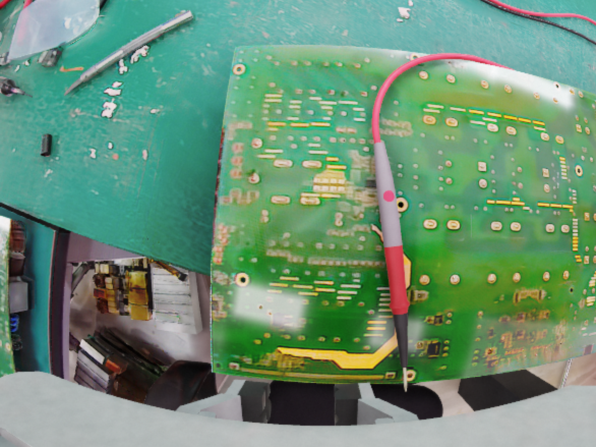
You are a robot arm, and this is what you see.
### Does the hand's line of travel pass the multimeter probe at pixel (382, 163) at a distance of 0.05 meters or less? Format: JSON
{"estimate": false}

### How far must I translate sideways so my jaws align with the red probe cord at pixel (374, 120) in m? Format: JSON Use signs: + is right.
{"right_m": 0.036}

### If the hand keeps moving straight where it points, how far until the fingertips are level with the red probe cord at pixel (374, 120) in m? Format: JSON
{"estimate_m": 0.034}

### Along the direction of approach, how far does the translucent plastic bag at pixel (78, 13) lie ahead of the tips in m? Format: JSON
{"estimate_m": 0.060}

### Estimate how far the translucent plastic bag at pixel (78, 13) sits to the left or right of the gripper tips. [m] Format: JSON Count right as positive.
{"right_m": -0.235}

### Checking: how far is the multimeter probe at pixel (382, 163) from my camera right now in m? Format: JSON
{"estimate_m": 0.161}

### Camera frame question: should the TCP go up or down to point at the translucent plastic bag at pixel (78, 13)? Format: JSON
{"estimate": "up"}

